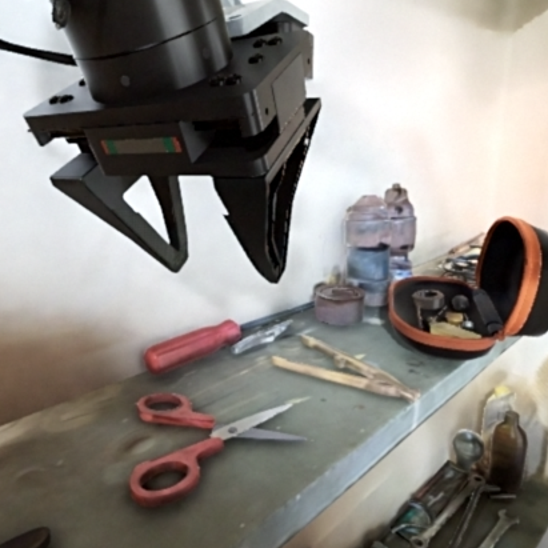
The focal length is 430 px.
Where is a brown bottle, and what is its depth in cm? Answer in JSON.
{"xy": [510, 444], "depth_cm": 78.2}
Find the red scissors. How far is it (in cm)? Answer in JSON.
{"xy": [242, 428], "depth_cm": 29.0}
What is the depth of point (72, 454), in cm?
27.8
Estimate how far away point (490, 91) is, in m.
0.743
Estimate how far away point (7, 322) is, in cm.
30.1
